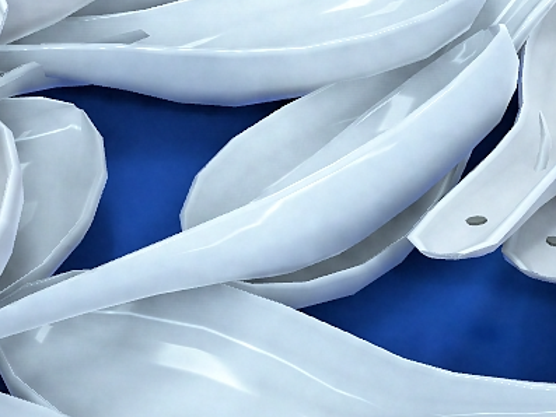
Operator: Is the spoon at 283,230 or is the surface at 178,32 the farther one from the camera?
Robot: The surface at 178,32.
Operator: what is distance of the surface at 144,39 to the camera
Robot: 41.1 centimetres.
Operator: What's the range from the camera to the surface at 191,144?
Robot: 40.9 centimetres.
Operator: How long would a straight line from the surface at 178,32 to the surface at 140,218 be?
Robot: 4.4 centimetres.
